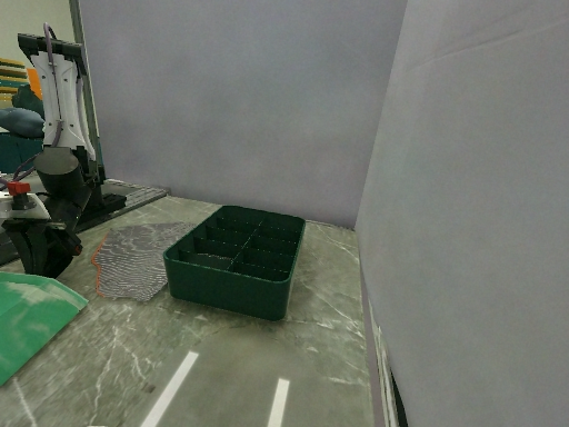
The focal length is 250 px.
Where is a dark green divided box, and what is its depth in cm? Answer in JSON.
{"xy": [276, 247], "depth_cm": 59.9}
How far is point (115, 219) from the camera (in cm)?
73.4
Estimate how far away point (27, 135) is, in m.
1.157
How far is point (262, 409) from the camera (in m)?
0.318
